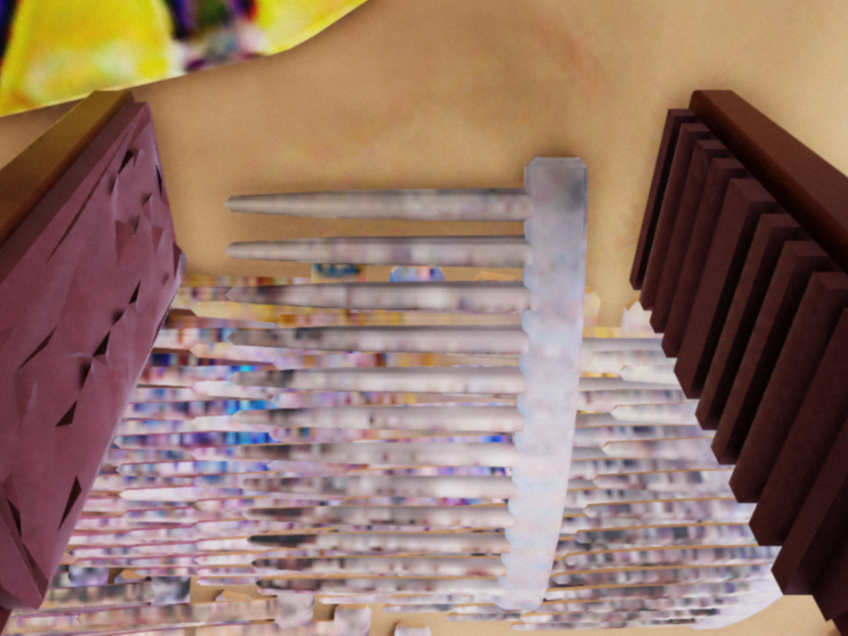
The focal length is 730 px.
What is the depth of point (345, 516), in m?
0.097
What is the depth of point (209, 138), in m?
0.088
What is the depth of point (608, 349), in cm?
9.4
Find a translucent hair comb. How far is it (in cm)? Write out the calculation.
Position in the image: (539, 448)
Opposite edges: (232, 382), (578, 382)
Size in the image = 578 − 232 = 346 px
True size ≈ 4.2 cm
Depth = focal length × true size / size in the image = 730 × 4.2 / 346 = 8.9 cm
